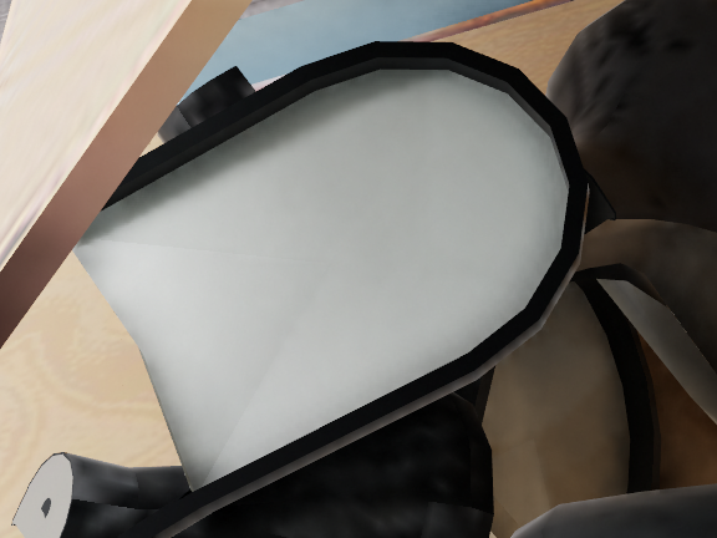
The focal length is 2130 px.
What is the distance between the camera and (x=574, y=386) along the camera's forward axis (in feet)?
0.998

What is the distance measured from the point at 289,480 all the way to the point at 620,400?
7.9cm

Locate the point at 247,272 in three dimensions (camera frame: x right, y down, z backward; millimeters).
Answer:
(-13, 0, -252)

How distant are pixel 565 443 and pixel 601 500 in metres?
0.075

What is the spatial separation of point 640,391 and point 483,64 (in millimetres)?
79

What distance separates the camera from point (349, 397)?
0.803 feet

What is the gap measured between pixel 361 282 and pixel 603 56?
5.9 cm

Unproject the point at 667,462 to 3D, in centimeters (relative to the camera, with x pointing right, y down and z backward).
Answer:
(4.5, 2.8, -31.2)

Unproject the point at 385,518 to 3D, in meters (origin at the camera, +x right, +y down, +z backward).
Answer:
(0.003, 0.029, -0.247)

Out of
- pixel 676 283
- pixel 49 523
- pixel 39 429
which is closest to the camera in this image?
pixel 49 523

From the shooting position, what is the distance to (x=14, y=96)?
175 millimetres

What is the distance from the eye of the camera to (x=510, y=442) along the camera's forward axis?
0.932ft

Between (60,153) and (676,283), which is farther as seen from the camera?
(676,283)

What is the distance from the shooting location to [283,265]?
0.827 feet

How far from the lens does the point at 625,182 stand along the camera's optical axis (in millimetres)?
263

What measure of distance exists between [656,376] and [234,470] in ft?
0.344

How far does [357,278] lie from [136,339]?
27mm

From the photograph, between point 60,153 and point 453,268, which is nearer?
point 60,153

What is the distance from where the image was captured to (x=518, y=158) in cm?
25.2

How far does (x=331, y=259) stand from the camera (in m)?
0.252

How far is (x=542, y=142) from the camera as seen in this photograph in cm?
25.2

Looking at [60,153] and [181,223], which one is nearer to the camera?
[60,153]

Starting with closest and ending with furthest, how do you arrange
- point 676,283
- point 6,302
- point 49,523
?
point 6,302 < point 49,523 < point 676,283
